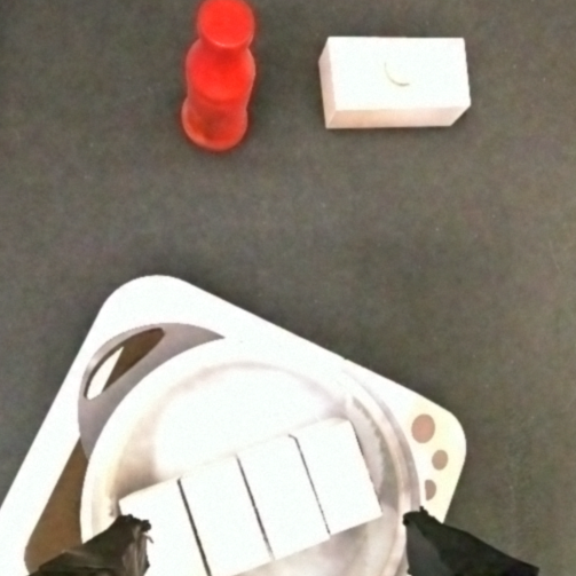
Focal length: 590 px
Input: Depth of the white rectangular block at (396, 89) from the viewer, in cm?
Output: About 28.9 cm.
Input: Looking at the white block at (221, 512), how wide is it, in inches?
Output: Approximately 0.8 in.
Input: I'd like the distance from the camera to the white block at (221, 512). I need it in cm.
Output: I'd say 20.3 cm.
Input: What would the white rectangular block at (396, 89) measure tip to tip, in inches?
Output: I make the white rectangular block at (396, 89) about 2.9 in.
